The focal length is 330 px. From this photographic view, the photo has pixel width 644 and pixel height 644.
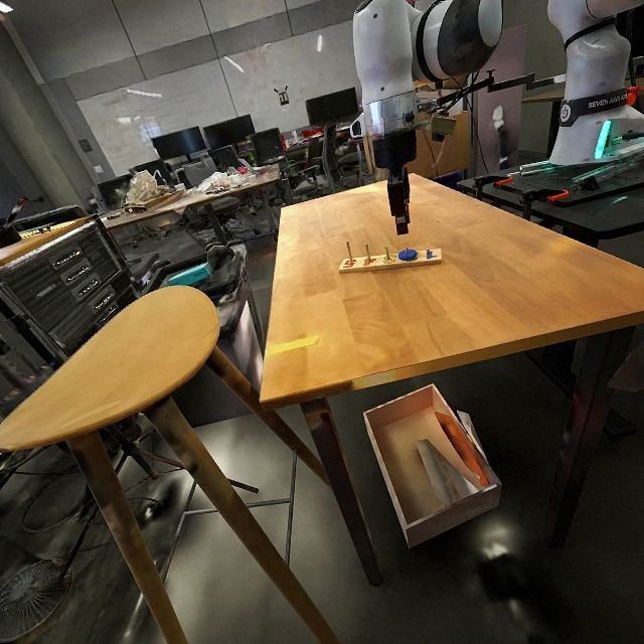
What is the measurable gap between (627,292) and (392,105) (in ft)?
1.444

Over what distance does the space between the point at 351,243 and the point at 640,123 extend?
722 mm

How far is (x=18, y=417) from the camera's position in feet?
1.699

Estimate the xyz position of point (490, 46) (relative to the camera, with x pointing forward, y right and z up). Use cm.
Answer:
(47.4, 24.3, 39.7)

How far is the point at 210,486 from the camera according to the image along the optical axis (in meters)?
0.548

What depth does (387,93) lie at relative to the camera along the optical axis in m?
0.511

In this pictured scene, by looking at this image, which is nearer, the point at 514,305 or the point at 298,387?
the point at 298,387

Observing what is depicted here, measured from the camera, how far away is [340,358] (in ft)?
1.595

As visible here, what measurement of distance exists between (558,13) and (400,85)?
1.898 ft

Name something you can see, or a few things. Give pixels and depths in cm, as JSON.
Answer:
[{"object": "stool", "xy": [116, 383], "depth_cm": 52.2}]

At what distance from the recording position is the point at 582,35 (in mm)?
721

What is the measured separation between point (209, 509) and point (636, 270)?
1004 millimetres

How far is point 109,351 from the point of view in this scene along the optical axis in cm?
63.4

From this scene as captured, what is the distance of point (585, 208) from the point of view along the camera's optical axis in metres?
0.713

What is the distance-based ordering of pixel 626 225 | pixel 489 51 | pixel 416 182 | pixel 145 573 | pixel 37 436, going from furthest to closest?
pixel 416 182, pixel 145 573, pixel 626 225, pixel 489 51, pixel 37 436

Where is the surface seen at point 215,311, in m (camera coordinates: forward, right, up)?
(0.636, -0.206, 0.020)

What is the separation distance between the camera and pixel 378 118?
534 mm

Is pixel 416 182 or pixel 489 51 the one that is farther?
pixel 416 182
